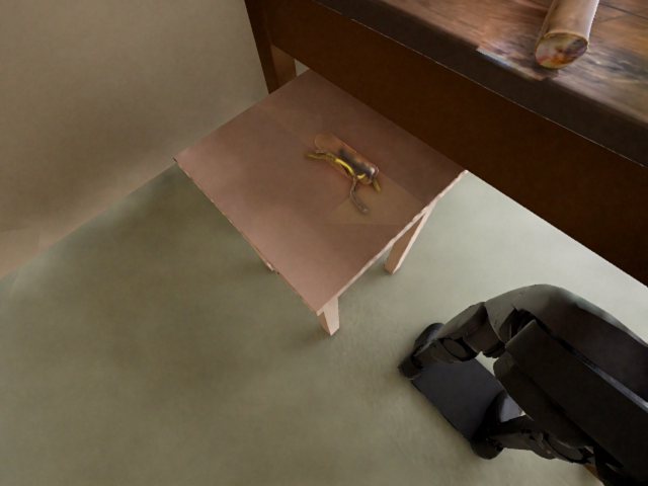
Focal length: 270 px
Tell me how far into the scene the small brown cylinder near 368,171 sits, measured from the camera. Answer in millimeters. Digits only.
424
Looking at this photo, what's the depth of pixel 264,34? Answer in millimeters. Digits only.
521
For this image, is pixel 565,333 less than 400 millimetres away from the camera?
Yes.
